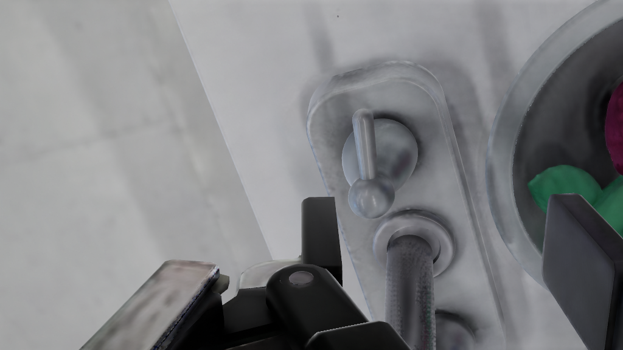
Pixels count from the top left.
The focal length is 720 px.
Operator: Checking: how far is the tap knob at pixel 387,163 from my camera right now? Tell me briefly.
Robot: Looks like 0.265 metres.
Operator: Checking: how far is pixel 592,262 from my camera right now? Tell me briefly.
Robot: Looks like 0.138 metres.
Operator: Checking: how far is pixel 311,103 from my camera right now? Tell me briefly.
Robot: Looks like 0.299 metres.
